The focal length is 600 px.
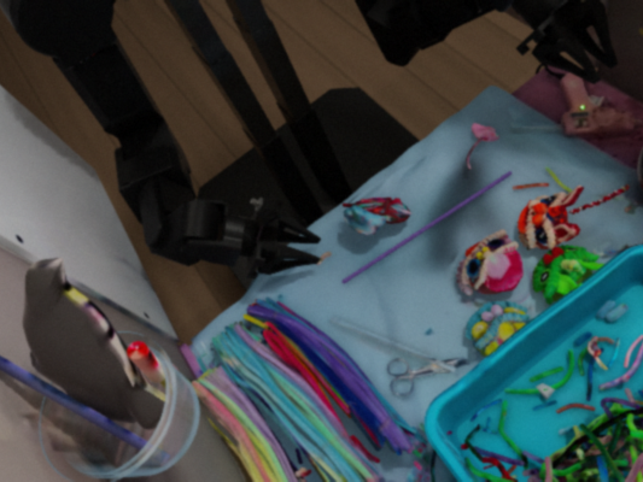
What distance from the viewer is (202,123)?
2.19 metres

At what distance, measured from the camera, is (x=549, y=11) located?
2.383ft

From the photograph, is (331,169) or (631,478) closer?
(631,478)

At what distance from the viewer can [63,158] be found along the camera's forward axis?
94.9 cm

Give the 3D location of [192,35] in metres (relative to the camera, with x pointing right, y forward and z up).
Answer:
(-0.216, 1.003, 0.344)

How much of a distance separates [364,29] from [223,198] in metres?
0.92

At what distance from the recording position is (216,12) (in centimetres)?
245.8

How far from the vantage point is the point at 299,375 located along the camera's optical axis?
80.6cm

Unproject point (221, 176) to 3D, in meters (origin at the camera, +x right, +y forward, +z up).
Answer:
(-0.289, 1.729, 0.186)

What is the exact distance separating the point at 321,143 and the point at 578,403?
83.0 centimetres

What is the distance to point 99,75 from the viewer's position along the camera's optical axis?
835 millimetres

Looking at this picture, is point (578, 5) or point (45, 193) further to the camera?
point (45, 193)

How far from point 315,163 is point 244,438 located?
2.585 ft

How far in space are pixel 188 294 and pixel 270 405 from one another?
3.695ft

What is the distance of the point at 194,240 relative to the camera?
81.9 centimetres

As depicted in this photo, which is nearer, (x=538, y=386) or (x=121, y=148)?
(x=538, y=386)

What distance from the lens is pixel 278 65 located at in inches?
45.11
